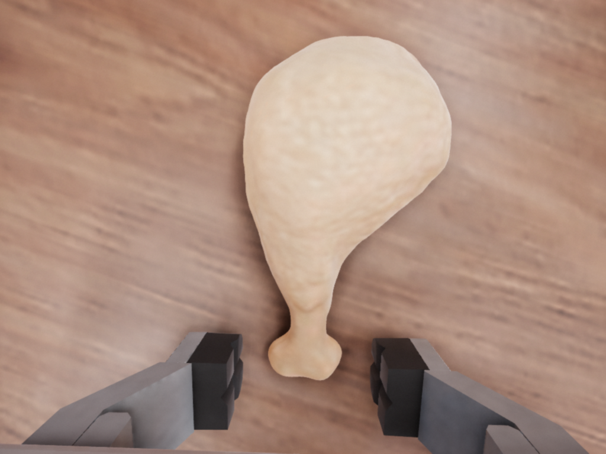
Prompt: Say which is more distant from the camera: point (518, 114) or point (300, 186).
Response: point (518, 114)

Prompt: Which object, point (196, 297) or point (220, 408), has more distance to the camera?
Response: point (196, 297)

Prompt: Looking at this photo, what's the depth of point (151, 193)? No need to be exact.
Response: 10 cm

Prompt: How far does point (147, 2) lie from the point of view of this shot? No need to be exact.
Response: 10 cm

